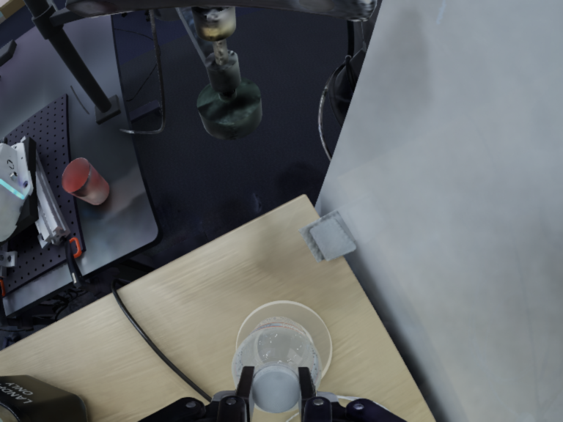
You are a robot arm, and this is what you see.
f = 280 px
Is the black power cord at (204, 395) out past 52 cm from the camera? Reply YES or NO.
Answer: NO
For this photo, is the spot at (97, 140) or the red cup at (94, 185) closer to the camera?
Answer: I'd say the red cup at (94, 185).
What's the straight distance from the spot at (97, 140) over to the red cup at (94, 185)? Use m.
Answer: Around 0.165 m.
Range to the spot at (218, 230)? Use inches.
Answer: Depth: 49.8 in.
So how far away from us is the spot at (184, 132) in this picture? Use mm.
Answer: The camera is 1435 mm from the spot at (184, 132).
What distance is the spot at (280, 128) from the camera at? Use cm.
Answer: Roughly 144.8 cm.
